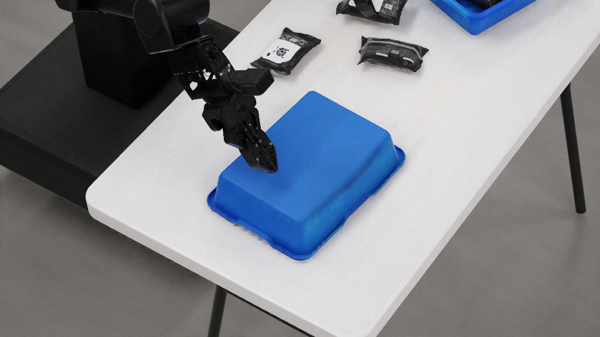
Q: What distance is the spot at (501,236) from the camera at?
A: 3.7 meters
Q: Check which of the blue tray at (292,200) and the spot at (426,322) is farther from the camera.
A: the spot at (426,322)
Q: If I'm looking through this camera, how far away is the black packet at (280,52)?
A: 3.0 meters
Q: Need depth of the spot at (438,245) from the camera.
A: 2.7 meters
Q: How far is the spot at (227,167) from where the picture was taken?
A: 2.8 meters
